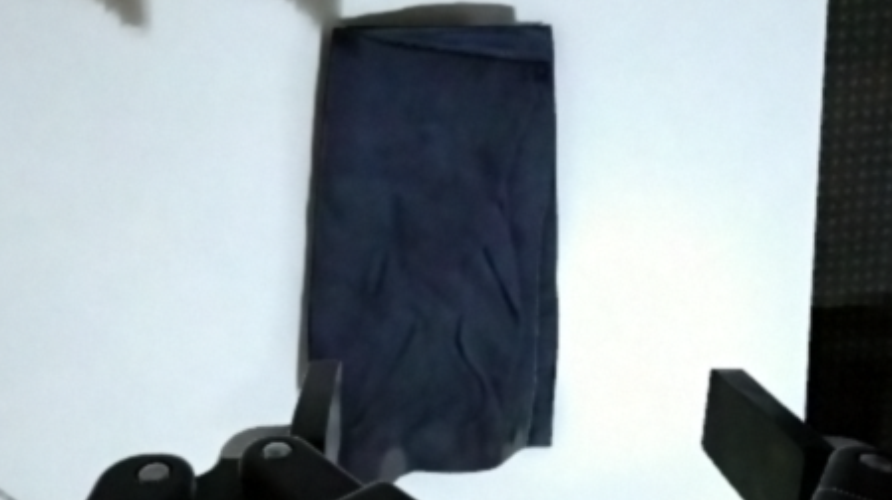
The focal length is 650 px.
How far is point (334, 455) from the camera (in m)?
0.14
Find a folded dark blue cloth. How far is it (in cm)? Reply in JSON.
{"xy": [446, 342], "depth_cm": 36.0}
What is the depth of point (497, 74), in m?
0.33
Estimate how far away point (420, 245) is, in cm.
35.7
